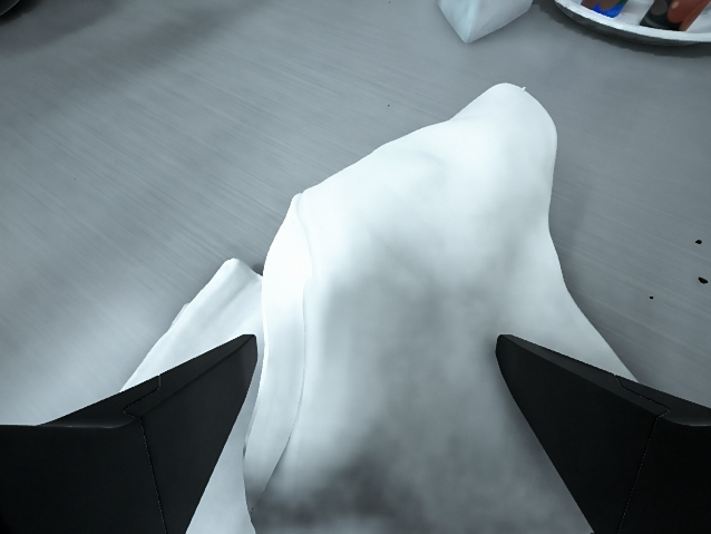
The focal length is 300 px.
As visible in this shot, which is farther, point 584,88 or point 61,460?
point 584,88

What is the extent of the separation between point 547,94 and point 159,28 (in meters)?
0.39

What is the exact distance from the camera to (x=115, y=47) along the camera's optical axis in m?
0.29

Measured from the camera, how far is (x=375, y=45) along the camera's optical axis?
29.5 cm

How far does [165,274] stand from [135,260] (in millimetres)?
23

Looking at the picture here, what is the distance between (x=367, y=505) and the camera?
0.08m

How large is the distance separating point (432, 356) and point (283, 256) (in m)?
0.06

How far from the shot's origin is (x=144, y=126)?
0.24 metres

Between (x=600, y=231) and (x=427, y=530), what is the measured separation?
19.9 cm

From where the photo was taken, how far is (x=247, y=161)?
22.0cm

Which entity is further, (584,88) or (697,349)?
(584,88)

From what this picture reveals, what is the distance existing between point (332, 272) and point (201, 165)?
0.605 feet

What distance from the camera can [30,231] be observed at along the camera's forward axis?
19.0 cm

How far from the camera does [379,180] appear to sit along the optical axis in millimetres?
114

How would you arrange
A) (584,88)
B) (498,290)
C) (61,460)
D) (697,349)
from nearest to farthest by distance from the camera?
(61,460)
(498,290)
(697,349)
(584,88)

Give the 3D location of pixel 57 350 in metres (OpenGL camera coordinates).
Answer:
(-0.155, -0.043, -0.155)

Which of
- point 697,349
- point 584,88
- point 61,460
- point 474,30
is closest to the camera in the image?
point 61,460

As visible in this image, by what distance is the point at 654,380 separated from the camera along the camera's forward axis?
0.15 m

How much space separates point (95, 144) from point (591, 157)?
0.37 m

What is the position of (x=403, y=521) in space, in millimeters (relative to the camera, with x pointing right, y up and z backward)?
(12, -65, -77)

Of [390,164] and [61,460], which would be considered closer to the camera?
[61,460]

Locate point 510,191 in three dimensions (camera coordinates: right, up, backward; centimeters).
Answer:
(7.0, 3.4, -13.5)

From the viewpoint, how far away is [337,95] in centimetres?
25.7
